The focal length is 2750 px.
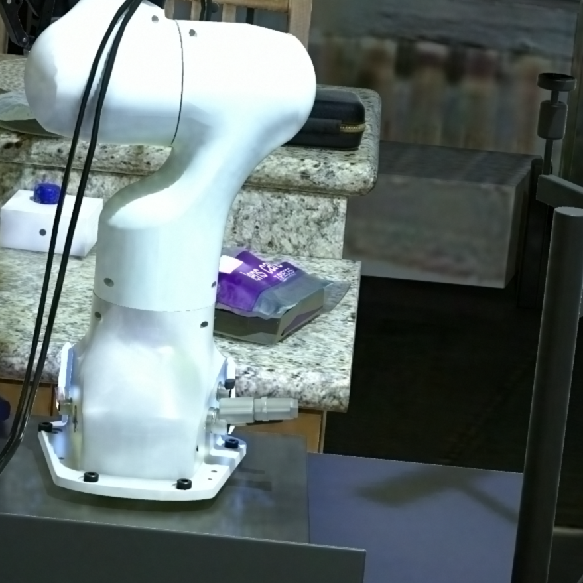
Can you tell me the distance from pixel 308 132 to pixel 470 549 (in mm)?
939

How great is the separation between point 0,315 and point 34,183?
1.235ft

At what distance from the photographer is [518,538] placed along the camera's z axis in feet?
7.043

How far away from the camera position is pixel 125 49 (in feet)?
7.719

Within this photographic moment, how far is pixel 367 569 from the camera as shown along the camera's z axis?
2309 millimetres

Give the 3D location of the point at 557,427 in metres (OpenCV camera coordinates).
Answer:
(0.205, 0.105, 2.117)

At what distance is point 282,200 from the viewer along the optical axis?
3.182 meters

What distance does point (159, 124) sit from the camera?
2374 mm

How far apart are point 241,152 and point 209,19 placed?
61.4 centimetres

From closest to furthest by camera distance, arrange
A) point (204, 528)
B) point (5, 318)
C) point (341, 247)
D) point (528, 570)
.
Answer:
point (528, 570) → point (204, 528) → point (5, 318) → point (341, 247)

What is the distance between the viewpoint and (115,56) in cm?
234.3

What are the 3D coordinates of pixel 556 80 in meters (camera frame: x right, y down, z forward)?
(0.227, -0.180, 2.353)

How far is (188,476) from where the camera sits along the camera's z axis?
237.4 centimetres

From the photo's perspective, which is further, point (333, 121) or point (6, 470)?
point (333, 121)

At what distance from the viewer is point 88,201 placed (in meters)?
3.164

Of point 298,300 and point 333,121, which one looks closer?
point 298,300

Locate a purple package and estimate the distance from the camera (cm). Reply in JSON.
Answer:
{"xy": [259, 293], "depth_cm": 283.1}

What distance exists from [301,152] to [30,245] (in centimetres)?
33.7
